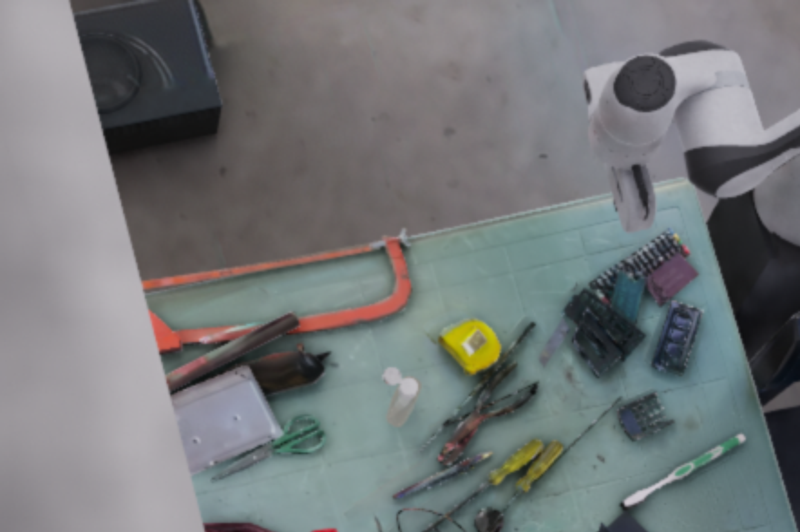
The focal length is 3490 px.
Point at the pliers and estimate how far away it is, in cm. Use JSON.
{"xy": [464, 435], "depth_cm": 446.0}
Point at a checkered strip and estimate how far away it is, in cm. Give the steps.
Pixel: (657, 256)
Edge pixels: (599, 296), (681, 240)
Apparent size = sqrt((681 - 599)**2 + (296 - 240)**2) = 99 px
Physical size ~ 13.6 cm
Distance = focal length * physical size / apparent size = 3490 * 13.6 / 99 = 479.4 cm
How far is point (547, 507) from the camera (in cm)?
445.4
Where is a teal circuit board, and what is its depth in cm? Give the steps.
Pixel: (619, 303)
Edge pixels: (622, 316), (631, 277)
Apparent size = sqrt((631 - 622)**2 + (316 - 277)**2) = 40 px
Physical size ~ 5.3 cm
Distance = focal length * physical size / apparent size = 3490 * 5.3 / 40 = 462.4 cm
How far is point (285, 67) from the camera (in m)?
5.390
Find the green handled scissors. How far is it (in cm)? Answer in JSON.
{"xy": [259, 455], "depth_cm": 442.4}
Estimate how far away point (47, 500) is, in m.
3.462
